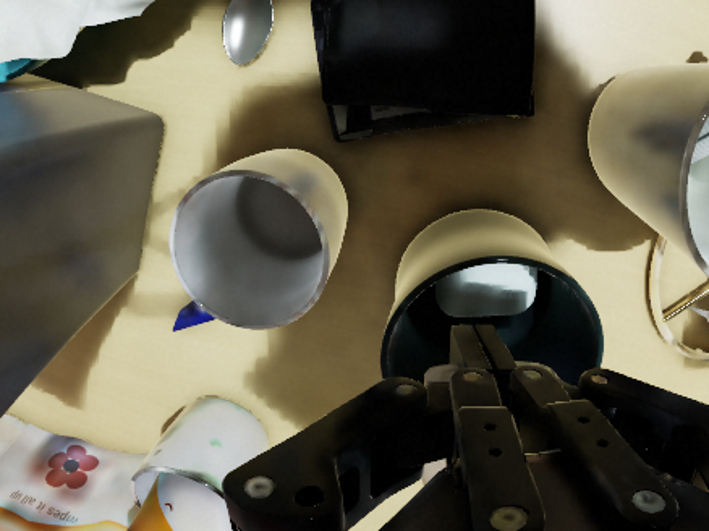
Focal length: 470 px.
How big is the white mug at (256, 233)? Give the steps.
Real size: about 9.3 cm
Opposite edges: (215, 317), (298, 150)
Size in the image = sqrt((298 - 215)^2 + (317 - 150)^2) = 186 px
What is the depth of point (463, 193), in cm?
26.8
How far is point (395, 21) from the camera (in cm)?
21.6
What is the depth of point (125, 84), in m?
0.253
